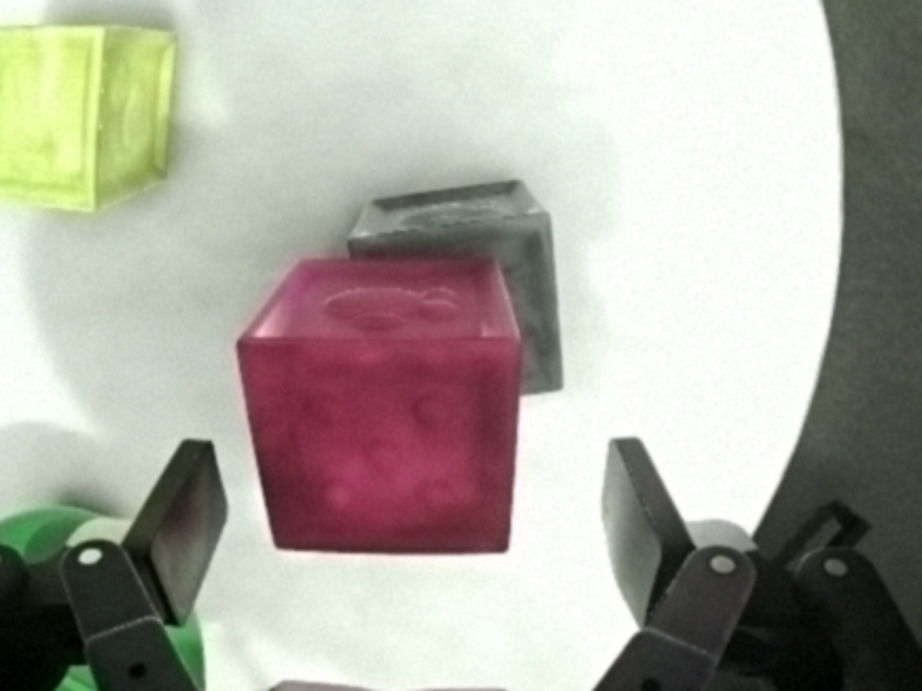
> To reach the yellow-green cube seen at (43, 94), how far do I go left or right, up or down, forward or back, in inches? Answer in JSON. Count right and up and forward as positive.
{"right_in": -4.3, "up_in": 3.4, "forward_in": 1.3}
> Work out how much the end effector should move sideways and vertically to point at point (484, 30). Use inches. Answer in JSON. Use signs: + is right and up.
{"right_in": 0.8, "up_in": 4.0}
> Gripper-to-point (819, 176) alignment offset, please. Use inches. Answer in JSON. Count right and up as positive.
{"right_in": 6.1, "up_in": 2.2}
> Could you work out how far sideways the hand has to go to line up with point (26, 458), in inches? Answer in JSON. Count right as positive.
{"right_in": -8.1}
